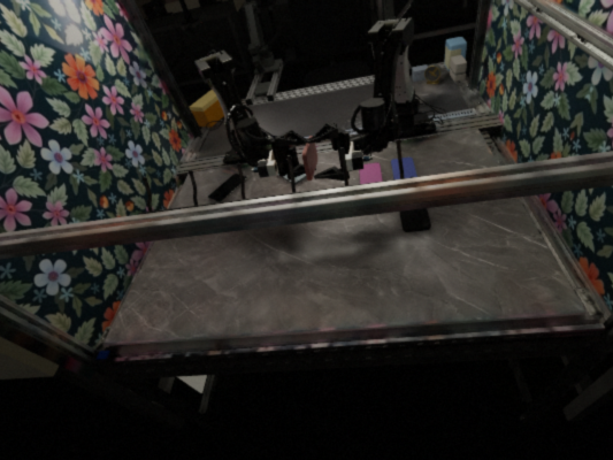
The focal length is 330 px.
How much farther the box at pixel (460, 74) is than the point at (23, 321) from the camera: 612 millimetres.
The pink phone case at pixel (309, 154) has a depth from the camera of 826 millimetres.
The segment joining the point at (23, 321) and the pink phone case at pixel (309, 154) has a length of 719 millimetres.
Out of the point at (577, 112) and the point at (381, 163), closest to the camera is the point at (577, 112).
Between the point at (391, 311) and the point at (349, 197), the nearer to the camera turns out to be the point at (349, 197).
